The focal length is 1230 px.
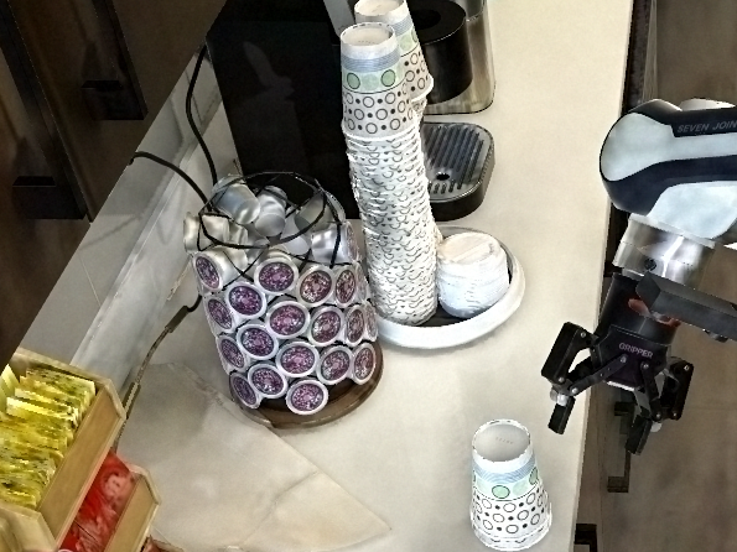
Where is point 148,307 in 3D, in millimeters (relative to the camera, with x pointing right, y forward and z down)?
(-296, 1691, 43)

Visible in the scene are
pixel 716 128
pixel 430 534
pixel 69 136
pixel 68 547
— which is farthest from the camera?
pixel 430 534

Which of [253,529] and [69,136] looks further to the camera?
[253,529]

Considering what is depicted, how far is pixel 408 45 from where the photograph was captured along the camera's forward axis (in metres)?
1.453

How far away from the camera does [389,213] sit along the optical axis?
4.861 feet

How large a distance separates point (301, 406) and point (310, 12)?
0.524 meters

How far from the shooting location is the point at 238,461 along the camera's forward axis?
4.873 feet

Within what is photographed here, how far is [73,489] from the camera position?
1.117 metres

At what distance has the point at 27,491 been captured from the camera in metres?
1.069

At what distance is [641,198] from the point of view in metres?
1.026

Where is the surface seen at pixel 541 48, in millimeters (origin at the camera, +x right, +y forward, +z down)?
(298, 2109, -391)

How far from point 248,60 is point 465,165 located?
0.354m

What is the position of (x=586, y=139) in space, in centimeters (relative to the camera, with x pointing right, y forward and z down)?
(33.6, 188.5, -21.1)

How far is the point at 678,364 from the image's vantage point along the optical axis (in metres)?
1.190

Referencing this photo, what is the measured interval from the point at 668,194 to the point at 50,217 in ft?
1.674

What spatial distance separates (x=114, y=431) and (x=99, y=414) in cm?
3.0

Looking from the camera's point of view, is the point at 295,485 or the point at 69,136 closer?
the point at 69,136

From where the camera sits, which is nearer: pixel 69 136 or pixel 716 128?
pixel 69 136

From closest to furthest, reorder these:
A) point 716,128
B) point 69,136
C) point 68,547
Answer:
1. point 69,136
2. point 716,128
3. point 68,547

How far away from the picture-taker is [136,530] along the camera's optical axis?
1.240 meters

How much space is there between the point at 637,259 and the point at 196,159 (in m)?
0.874

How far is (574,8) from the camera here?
219.9 cm
